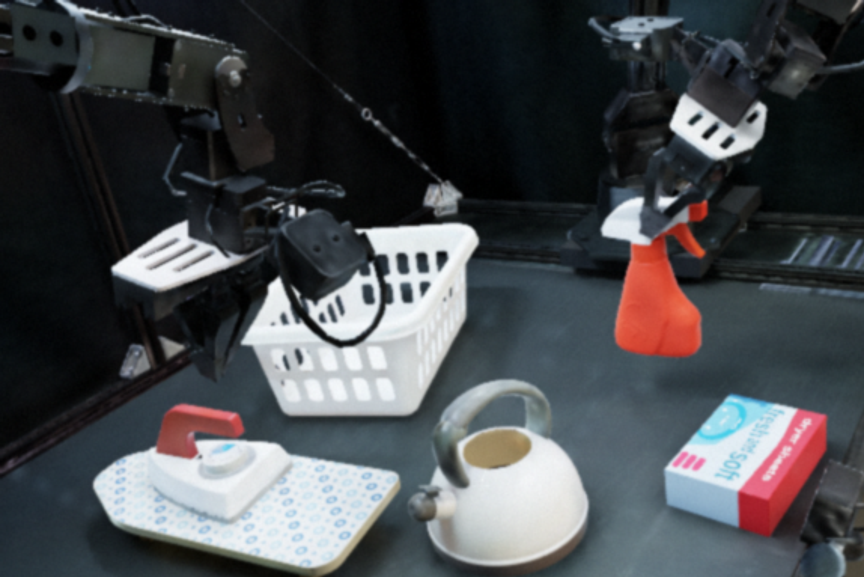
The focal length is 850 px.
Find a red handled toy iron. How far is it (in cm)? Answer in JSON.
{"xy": [217, 473], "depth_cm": 67.1}
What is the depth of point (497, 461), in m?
0.710
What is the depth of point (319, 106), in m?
1.193
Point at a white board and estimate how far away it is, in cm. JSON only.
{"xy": [288, 523], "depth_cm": 64.3}
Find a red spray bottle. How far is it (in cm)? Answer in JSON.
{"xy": [648, 293], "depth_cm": 74.1}
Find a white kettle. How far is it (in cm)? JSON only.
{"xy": [477, 526], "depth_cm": 59.8}
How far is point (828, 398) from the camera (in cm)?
75.7
